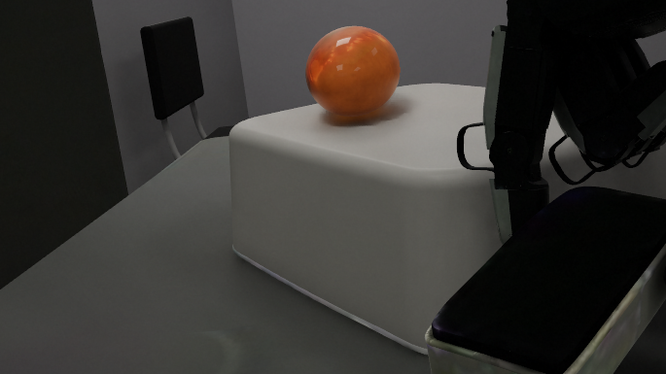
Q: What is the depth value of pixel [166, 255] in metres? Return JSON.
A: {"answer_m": 0.597}
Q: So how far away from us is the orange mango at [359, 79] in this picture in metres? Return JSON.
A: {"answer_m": 0.493}
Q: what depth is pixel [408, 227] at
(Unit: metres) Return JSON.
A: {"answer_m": 0.391}
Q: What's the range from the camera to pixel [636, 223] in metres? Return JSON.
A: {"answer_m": 0.299}
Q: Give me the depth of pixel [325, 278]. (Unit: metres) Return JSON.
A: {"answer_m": 0.465}
